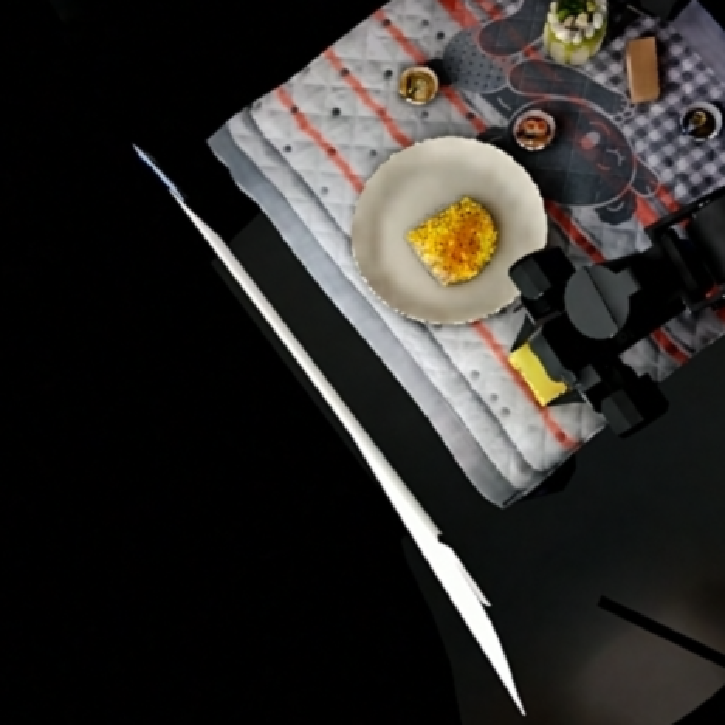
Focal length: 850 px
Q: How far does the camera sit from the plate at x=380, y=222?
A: About 900 mm
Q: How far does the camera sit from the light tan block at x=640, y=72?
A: About 880 mm
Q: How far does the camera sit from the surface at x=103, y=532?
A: About 701 mm
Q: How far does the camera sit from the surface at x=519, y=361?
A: About 831 mm
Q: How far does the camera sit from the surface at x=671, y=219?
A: About 651 mm
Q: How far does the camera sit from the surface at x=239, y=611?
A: About 693 mm
